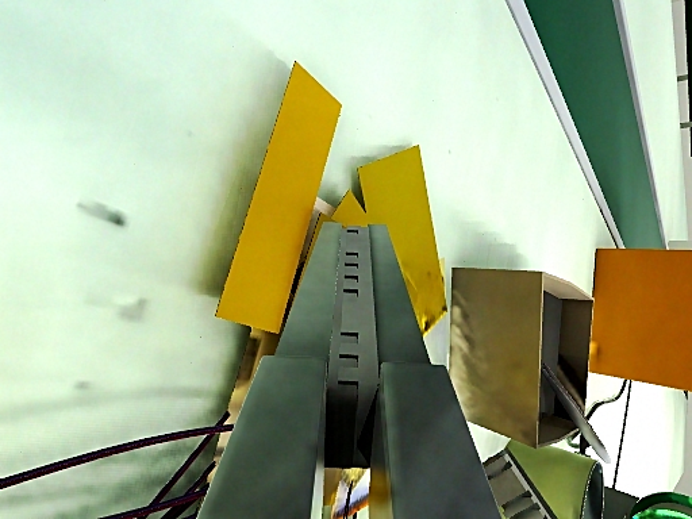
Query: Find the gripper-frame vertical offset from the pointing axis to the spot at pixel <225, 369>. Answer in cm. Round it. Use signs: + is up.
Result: -6
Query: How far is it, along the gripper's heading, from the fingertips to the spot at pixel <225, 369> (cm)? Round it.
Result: 4
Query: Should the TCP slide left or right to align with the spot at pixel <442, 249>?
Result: right
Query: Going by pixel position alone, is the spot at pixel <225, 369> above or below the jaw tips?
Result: Below.
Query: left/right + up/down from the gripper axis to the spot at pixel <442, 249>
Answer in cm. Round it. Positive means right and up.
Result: (5, -7)
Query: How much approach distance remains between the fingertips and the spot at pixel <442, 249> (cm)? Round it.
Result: 16
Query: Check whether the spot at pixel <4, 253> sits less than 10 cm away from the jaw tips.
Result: Yes.
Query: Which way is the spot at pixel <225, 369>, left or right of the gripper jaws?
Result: left
